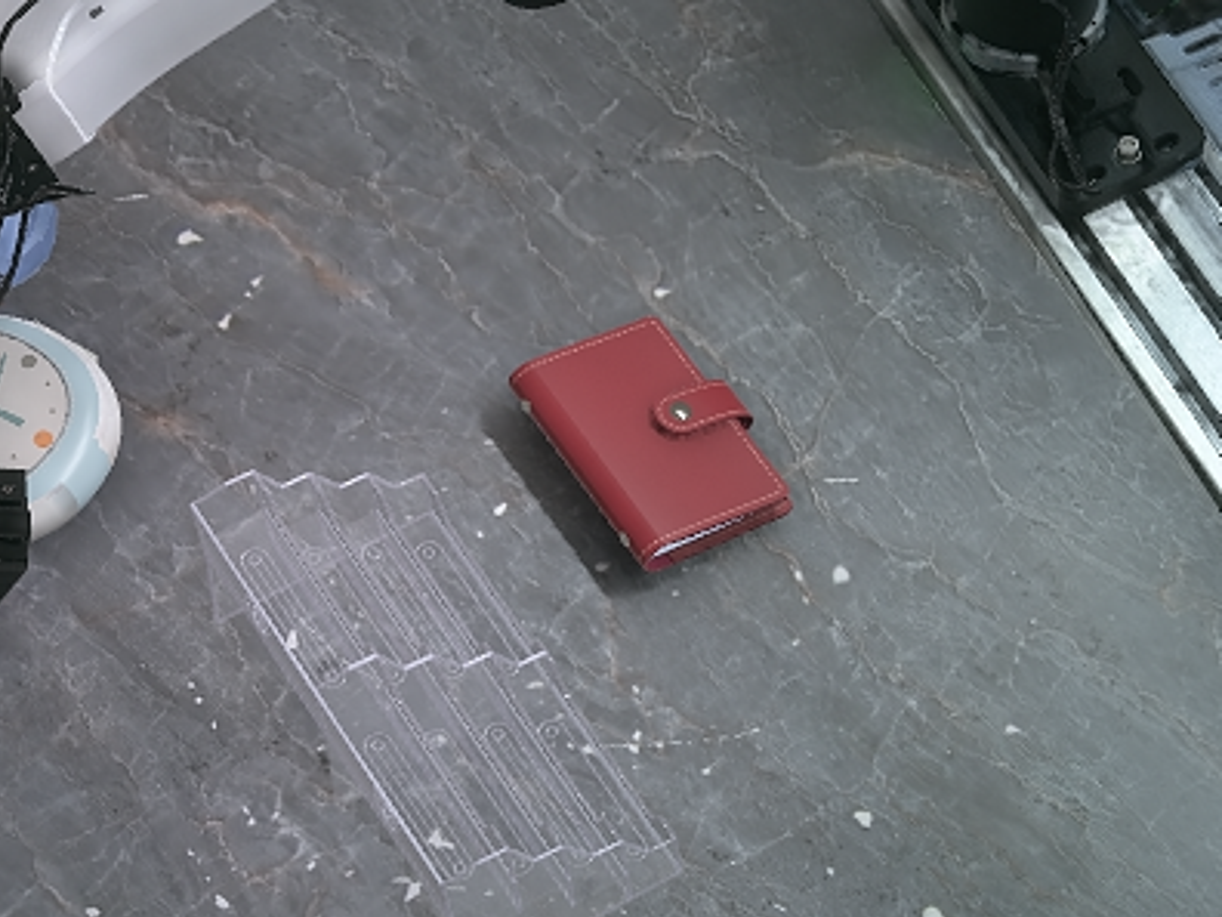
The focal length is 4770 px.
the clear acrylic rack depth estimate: 194 centimetres
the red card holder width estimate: 11 centimetres
